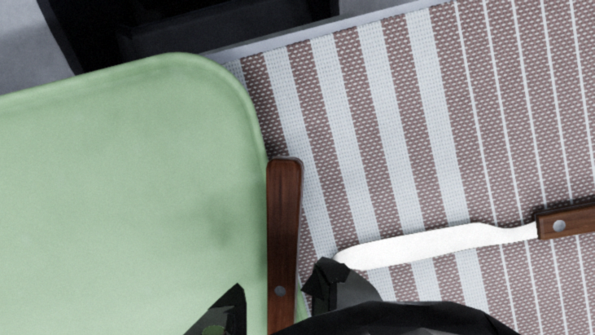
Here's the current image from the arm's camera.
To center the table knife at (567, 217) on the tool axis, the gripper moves 14.0 cm to the right and 3.7 cm up.
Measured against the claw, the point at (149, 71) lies left.
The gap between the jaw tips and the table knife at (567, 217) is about 14.6 cm.
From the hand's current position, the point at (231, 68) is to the left.
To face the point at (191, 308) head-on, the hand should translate 4.3 cm to the left and 1.4 cm down.
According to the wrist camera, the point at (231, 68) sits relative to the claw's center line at 10.6 cm up.
